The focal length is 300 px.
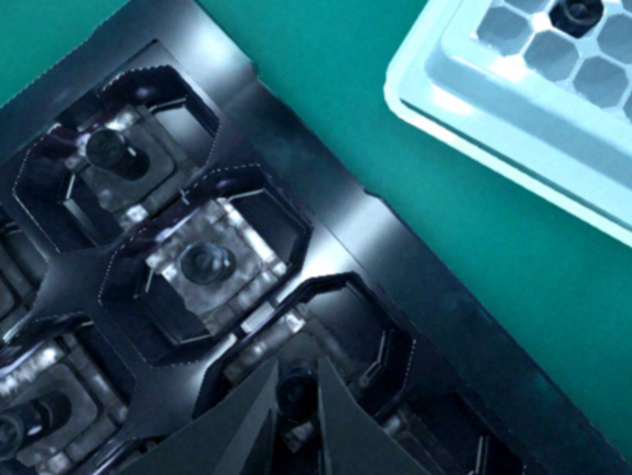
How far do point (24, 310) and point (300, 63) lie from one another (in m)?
0.150

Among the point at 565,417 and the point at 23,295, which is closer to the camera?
the point at 565,417

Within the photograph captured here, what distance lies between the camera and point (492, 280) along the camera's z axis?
12.5 cm

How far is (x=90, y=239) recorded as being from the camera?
12.6 cm

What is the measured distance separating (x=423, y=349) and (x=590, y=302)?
0.080 m

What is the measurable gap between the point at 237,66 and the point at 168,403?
0.402ft

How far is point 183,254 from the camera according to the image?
0.099 m

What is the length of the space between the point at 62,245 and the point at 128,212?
0.080 ft

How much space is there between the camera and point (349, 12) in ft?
0.452

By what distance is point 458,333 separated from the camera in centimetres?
10.3

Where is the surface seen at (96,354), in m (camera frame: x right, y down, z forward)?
(-0.088, 0.047, 0.122)

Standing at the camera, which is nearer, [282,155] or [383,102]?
[282,155]

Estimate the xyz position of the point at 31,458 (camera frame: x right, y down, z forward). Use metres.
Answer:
(-0.103, 0.080, 0.111)

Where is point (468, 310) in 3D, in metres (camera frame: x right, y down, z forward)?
(0.052, 0.025, 0.103)

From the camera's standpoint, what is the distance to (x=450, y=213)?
12.8 centimetres

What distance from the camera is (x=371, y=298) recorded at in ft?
0.390

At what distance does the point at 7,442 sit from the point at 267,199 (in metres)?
0.114

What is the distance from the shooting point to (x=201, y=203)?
0.123m

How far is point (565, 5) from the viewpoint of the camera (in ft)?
0.321

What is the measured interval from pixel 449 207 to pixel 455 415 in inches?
3.24
